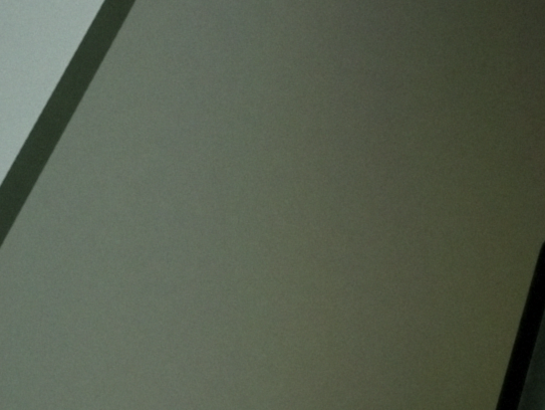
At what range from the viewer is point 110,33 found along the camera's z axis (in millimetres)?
355

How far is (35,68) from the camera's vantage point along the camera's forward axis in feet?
1.07

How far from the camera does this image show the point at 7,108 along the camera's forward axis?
32.1 cm

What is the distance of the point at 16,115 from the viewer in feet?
1.05

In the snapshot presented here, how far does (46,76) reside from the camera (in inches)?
12.82

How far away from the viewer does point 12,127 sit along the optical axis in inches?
12.51

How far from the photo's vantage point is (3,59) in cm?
32.9
